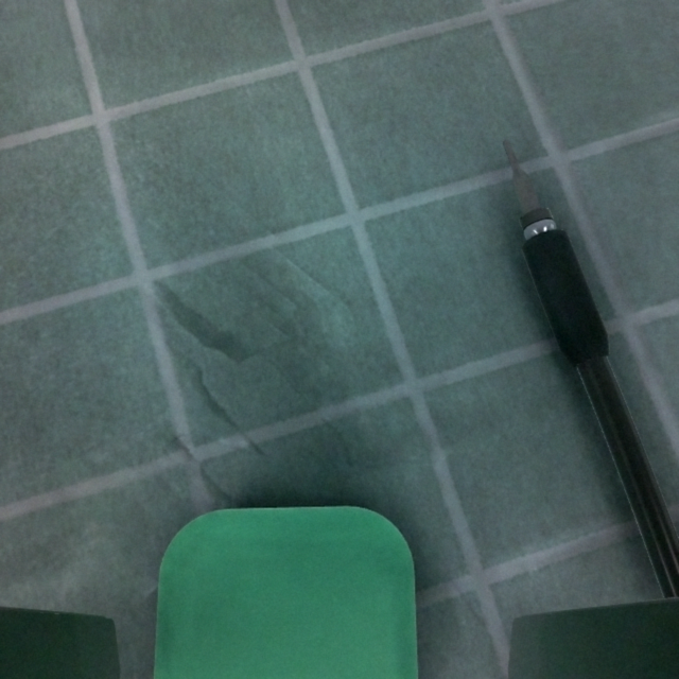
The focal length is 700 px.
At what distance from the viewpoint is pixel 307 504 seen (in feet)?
0.45

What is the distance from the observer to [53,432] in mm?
139

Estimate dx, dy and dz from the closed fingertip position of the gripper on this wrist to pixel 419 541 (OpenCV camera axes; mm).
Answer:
(19, -10, 22)

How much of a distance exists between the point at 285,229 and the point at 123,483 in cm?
6.1

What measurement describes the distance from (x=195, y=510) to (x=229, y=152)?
7.6 centimetres

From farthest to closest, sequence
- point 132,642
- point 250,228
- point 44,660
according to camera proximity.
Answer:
point 250,228, point 132,642, point 44,660

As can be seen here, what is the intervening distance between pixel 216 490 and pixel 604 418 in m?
0.08

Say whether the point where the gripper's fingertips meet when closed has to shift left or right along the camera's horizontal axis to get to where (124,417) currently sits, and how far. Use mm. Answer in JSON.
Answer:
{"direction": "left", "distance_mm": 39}

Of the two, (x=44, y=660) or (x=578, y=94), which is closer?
(x=44, y=660)

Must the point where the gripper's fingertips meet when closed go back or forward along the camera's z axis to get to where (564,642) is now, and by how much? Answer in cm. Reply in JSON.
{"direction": "back", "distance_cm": 2.6}

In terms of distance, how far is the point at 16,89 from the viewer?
0.515ft

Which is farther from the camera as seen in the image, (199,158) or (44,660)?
(199,158)

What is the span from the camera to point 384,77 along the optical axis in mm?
158

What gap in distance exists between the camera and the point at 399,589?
0.12 m

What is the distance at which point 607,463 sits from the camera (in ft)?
0.45

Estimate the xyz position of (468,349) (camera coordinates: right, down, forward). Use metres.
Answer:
(0.026, 0.002, 0.144)

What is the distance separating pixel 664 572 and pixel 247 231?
10.4cm

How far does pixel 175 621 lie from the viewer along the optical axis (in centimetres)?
11.3

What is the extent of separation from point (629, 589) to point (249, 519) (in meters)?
0.07

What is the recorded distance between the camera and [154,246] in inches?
5.84

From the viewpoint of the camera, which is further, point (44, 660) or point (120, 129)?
point (120, 129)

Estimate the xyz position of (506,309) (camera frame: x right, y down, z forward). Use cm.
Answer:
(3.5, -0.6, 14.6)

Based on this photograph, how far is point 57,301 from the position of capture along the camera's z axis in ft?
0.48

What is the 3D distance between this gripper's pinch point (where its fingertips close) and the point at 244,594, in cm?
1.4

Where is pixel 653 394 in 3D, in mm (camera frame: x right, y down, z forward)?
(63, 11, 141)

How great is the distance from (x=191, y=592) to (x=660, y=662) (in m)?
0.07

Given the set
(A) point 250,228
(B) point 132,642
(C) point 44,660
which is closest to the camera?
(C) point 44,660
